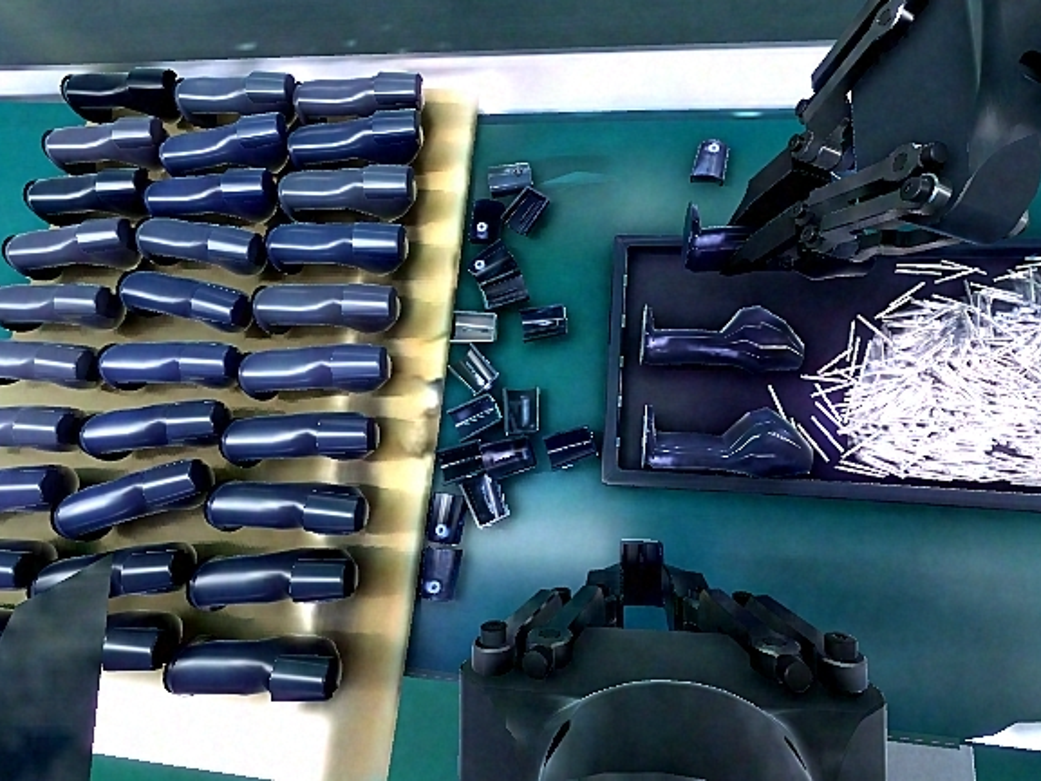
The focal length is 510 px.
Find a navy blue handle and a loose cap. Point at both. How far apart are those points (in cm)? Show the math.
Navy blue handle: pixel (246, 581), depth: about 26.7 cm
Loose cap: pixel (474, 369), depth: about 31.9 cm
Offset in the image plane: about 15.7 cm
Depth offset = 31.9 - 26.7 = 5.2 cm
Distance = sqrt(offset in the image plane^2 + depth offset^2) = sqrt(15.7^2 + 5.2^2) = 16.5 cm
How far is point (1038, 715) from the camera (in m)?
0.247
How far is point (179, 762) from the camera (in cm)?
28.1
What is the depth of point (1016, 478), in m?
0.270
